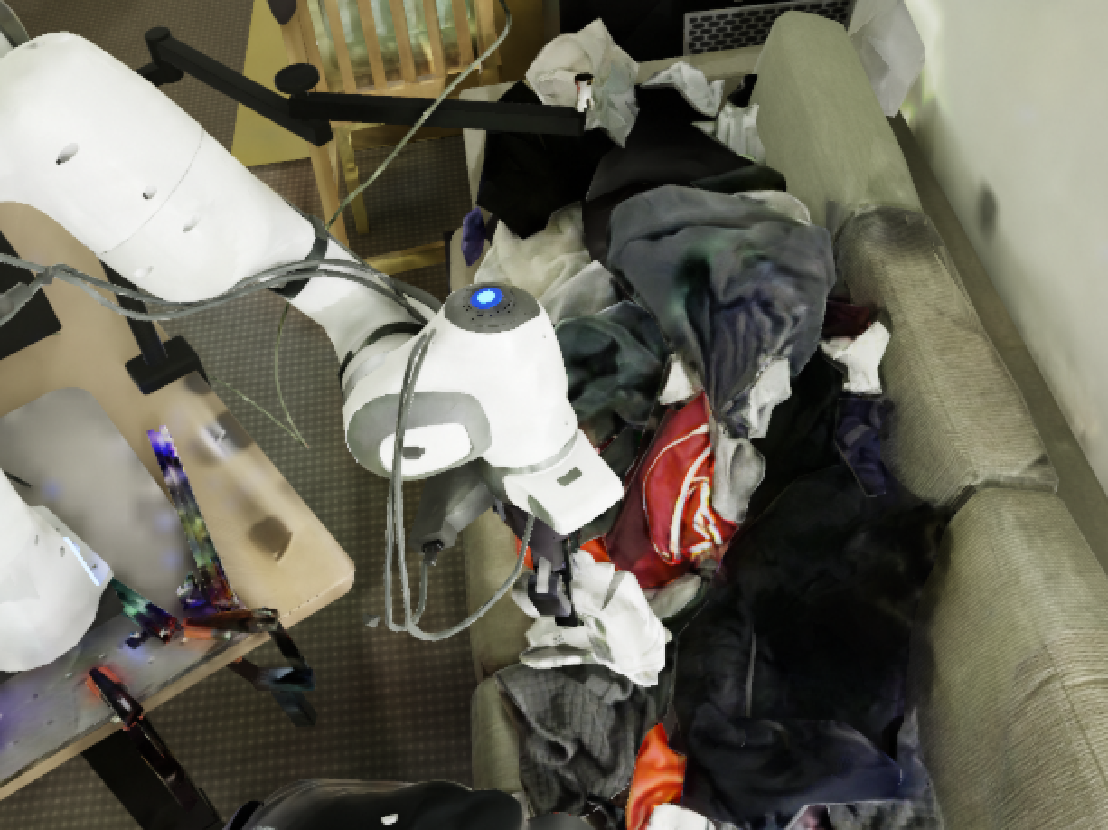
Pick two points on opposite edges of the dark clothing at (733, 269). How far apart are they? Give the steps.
Physical span ≈ 26.1 cm
Edge pixels: (658, 326), (800, 219)
Span in the image = √((800 − 658)² + (326 − 219)²) = 178 px
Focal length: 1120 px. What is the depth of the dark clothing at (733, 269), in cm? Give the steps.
Distance from the camera = focal length × physical span / span in the image = 1120 × 26.1 / 178 = 164.2 cm
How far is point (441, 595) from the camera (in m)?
2.308
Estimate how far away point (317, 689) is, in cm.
220.5
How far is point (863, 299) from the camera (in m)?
1.616
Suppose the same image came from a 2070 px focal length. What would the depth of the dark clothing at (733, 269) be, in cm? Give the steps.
Distance from the camera = focal length × physical span / span in the image = 2070 × 26.1 / 178 = 303.5 cm
